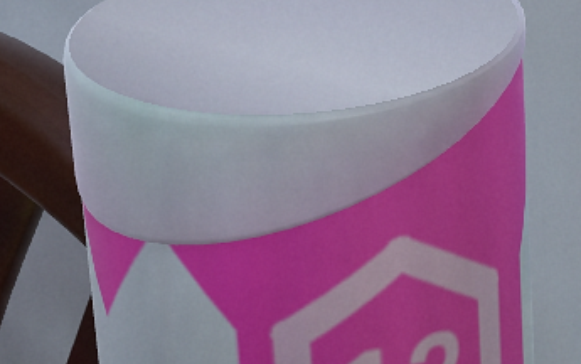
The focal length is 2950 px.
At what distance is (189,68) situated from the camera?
0.419 metres

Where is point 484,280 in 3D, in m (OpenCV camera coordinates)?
(0.028, 0.014, 0.425)

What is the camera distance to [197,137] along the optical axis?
1.329 feet

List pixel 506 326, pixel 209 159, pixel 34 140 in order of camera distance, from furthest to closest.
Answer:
1. pixel 34 140
2. pixel 506 326
3. pixel 209 159

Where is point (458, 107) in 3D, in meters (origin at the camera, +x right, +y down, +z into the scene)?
(0.023, -0.010, 0.410)

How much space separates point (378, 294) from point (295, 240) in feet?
0.049

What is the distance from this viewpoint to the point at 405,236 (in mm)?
412

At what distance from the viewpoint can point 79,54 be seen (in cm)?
42.7

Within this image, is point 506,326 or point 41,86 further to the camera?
point 41,86

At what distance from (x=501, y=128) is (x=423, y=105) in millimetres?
19

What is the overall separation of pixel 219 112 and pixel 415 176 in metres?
0.029

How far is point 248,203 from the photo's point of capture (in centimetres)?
40.7

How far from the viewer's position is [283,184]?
0.405 m

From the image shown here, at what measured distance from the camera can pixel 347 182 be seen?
15.97 inches

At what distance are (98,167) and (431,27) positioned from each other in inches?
2.07

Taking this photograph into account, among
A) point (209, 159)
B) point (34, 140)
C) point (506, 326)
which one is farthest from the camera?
point (34, 140)

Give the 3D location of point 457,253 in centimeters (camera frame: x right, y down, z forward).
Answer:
(2.4, 1.0, 41.9)

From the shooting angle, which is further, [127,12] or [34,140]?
[34,140]

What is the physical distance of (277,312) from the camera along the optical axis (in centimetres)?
41.4

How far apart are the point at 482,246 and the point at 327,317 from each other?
0.084ft

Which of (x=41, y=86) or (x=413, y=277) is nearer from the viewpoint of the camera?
(x=413, y=277)

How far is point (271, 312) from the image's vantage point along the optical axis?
1.359 feet

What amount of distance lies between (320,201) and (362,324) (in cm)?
2.1
